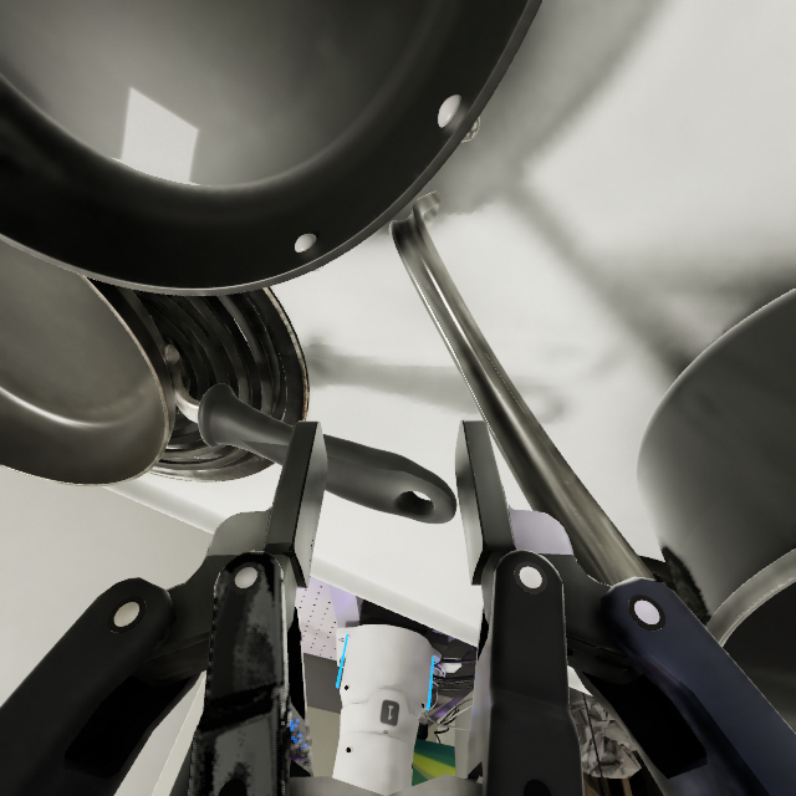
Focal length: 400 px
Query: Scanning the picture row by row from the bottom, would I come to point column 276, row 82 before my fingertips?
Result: Nope.
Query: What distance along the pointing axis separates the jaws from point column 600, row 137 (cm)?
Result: Point column 600, row 137 is 11.5 centimeters ahead.
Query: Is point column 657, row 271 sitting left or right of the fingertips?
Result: Should be right.
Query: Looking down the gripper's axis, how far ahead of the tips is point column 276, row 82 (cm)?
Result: Looks like 11.6 centimeters.
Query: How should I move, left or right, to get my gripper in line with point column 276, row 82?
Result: Left, no doubt.
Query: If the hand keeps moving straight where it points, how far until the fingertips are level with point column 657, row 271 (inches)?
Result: I'd say 4.1 inches.
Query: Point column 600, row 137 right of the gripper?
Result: yep
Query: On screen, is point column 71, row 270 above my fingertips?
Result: Yep.
